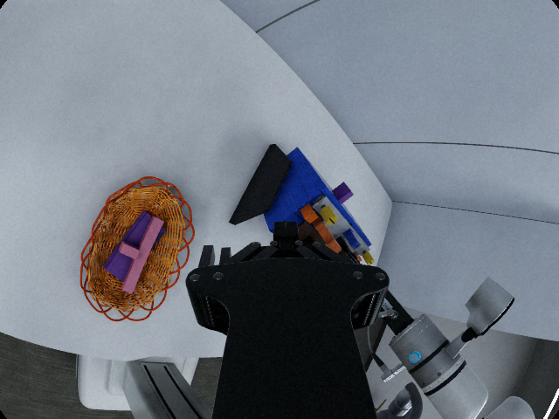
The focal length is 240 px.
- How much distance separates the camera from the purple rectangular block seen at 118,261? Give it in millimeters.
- 232 mm
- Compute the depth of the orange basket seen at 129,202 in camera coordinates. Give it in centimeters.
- 24.6 cm
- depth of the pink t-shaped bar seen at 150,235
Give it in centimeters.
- 25.2 cm
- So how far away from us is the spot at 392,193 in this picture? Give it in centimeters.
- 84.1 cm
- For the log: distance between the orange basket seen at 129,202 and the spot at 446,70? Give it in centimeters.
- 50.9 cm
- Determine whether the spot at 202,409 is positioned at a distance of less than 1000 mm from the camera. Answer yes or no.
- yes
